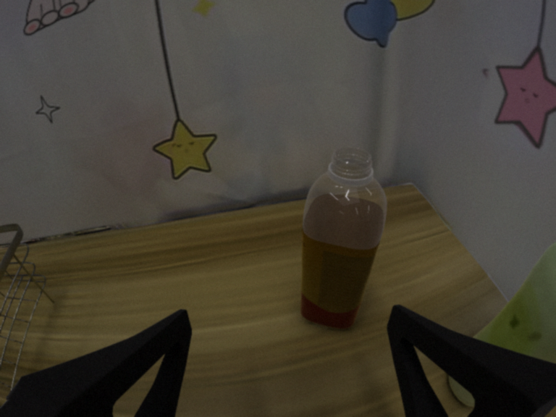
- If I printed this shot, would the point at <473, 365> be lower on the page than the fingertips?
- yes
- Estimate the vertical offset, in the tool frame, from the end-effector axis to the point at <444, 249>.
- down by 0.075 meters
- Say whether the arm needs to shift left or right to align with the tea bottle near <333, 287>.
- right
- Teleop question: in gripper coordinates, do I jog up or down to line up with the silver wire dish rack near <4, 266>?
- down
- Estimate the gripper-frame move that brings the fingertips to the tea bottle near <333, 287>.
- right by 0.037 meters / down by 0.043 meters / forward by 0.085 meters
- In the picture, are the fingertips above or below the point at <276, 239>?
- below
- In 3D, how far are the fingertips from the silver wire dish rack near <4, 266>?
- 0.300 meters
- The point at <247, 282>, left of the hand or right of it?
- left
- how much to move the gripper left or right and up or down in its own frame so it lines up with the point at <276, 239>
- left by 0.011 meters / down by 0.074 meters
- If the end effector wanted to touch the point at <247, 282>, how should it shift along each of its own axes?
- left by 0.042 meters / down by 0.097 meters / forward by 0.167 meters
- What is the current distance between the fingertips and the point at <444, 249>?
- 0.301 meters
